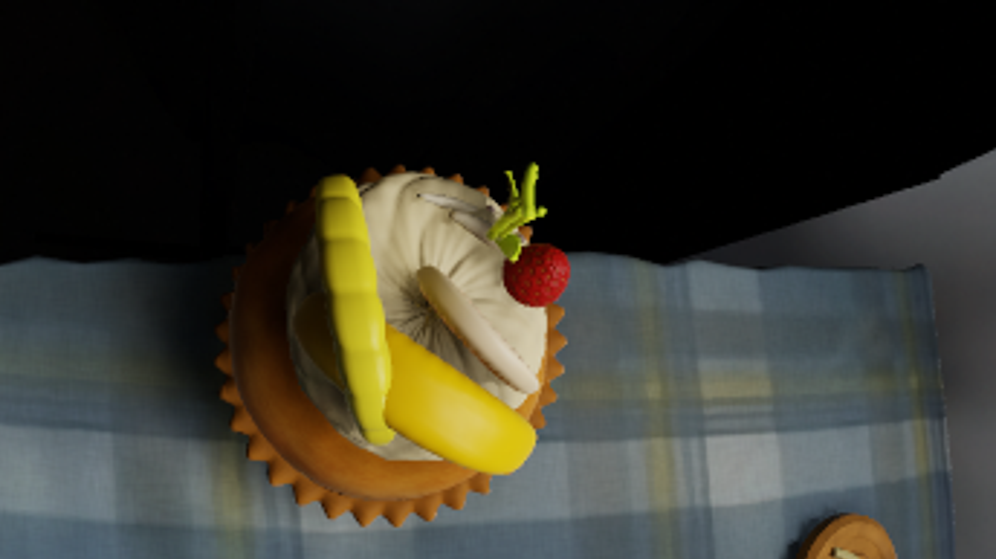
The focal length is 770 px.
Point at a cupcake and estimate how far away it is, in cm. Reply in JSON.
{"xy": [343, 369], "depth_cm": 10.6}
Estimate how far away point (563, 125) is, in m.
0.737
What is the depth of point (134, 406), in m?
0.153
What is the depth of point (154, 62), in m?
0.770
